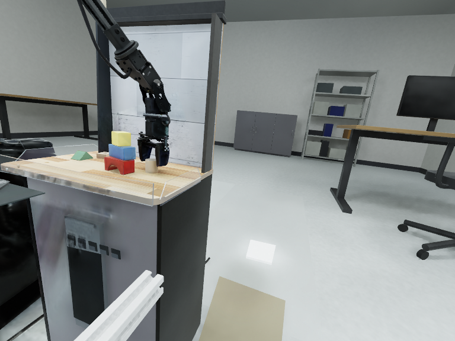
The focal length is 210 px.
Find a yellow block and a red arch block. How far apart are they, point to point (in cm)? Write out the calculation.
Yellow block: pixel (123, 137), depth: about 44.5 cm
Red arch block: pixel (118, 163), depth: about 44.1 cm
Difference across the image: about 5.7 cm
Depth difference = 44.5 - 44.1 = 0.4 cm
Distance = sqrt(difference across the image^2 + depth difference^2) = sqrt(5.7^2 + 0.4^2) = 5.7 cm
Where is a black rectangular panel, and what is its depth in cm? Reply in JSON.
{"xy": [83, 256], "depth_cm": 42.1}
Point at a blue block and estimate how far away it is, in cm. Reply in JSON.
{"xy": [117, 150], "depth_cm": 44.7}
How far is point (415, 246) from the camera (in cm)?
132.0
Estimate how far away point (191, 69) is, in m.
0.522
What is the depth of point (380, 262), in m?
1.120
